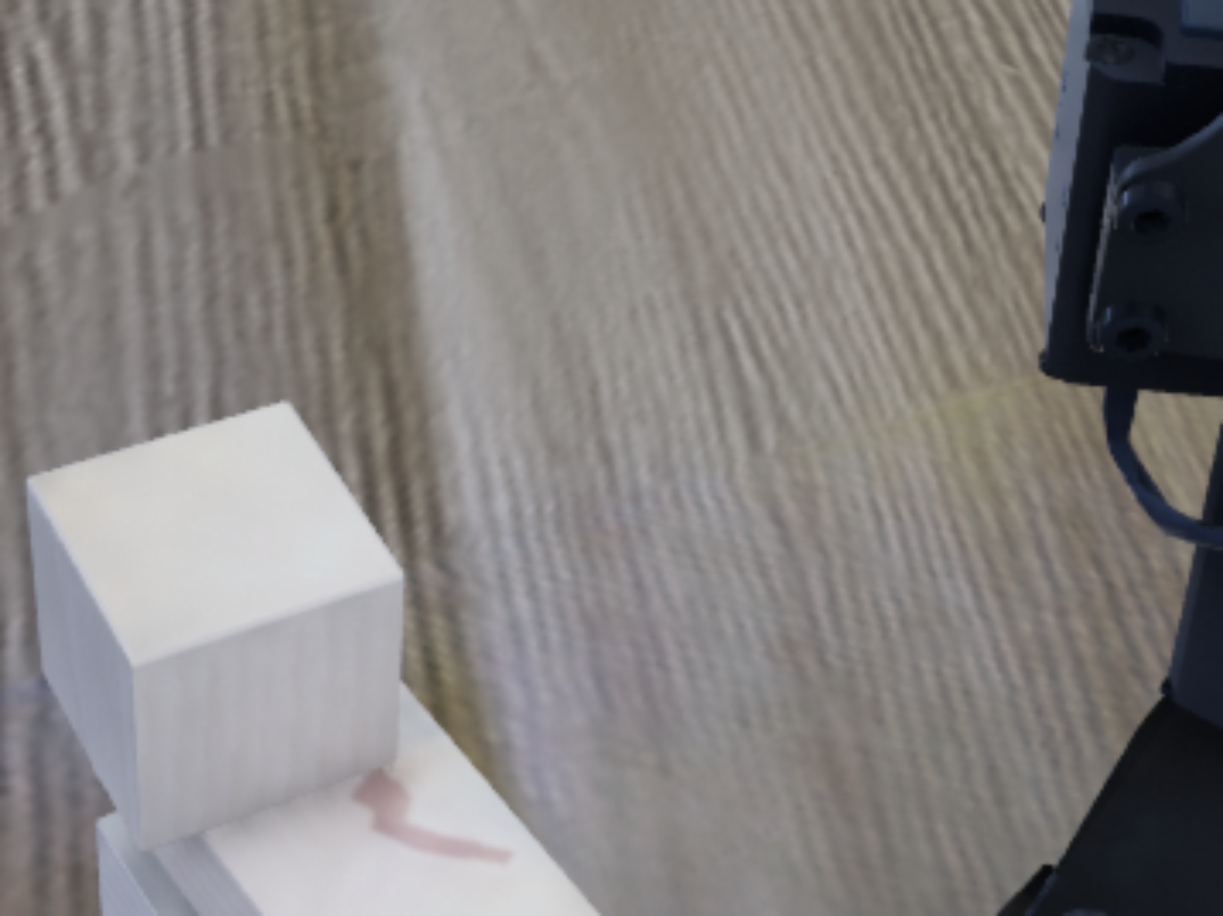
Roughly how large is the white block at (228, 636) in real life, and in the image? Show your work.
Real size ~ 4.0 cm
Endpoints: (157, 441), (287, 799)
Size in pixels = sqrt((287 - 157)**2 + (799 - 441)**2) = 381 px
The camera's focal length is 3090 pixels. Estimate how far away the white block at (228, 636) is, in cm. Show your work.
Distance = focal length * real size / size in pixels = 3090 * 4.0 / 381 = 32.4 cm
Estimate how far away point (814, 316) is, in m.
0.496
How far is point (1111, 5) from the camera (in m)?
0.248
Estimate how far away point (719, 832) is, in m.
0.410
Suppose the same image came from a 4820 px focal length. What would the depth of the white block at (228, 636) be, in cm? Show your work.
Distance = focal length * real size / size in pixels = 4820 * 4.0 / 381 = 50.6 cm
